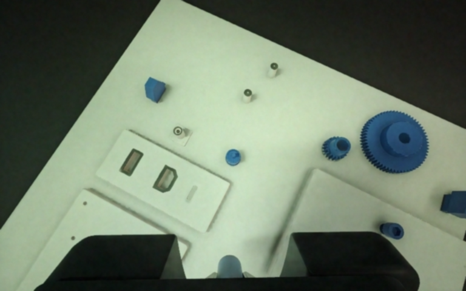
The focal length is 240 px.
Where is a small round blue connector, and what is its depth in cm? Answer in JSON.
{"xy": [232, 159], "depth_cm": 22.1}
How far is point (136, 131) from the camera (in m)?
0.239
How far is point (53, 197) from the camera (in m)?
0.223
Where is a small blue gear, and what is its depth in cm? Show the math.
Position in the image: (342, 147)
Edge pixels: (324, 152), (349, 143)
Size in pixels = sqrt((349 - 324)**2 + (152 - 143)**2) = 27 px
Physical size ~ 2.6 cm
Depth = focal length * physical size / size in pixels = 240 * 2.6 / 27 = 23.1 cm
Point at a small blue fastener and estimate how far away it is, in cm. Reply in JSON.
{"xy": [395, 230], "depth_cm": 19.9}
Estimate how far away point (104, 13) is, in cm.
27.7
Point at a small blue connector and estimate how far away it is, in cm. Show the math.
Position in the image: (152, 89)
Edge pixels: (148, 98), (159, 80)
Size in pixels = sqrt((159 - 148)**2 + (98 - 80)**2) = 21 px
Physical size ~ 2.1 cm
Depth = focal length * physical size / size in pixels = 240 * 2.1 / 21 = 24.0 cm
